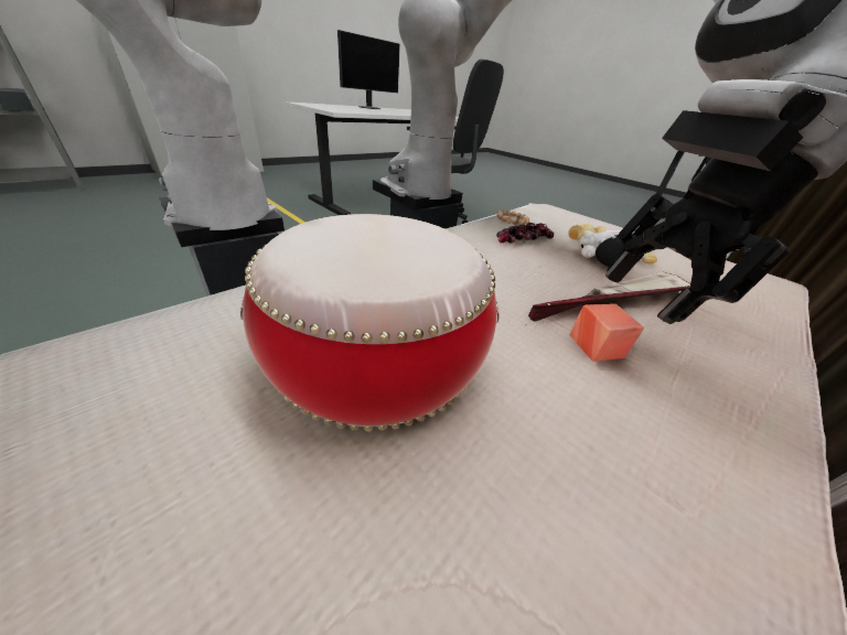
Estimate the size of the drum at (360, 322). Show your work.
True size ≈ 20.0 cm
Edge pixels: (244, 322), (498, 322)
Size in the image = 498 − 244 = 254 px
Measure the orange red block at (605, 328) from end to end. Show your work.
True size ≈ 7.5 cm
Edge pixels: (587, 356), (620, 307)
Size in the image = √((620 − 587)² + (356 − 307)²) = 59 px
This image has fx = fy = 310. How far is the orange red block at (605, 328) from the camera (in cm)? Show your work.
Depth = focal length × true size ÷ size in the image = 310 × 7.5 ÷ 59 = 39.4 cm
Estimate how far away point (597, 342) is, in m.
0.371
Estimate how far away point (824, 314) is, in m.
0.702
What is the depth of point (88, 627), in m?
0.166
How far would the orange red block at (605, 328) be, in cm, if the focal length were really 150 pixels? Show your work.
Depth = focal length × true size ÷ size in the image = 150 × 7.5 ÷ 59 = 19.1 cm
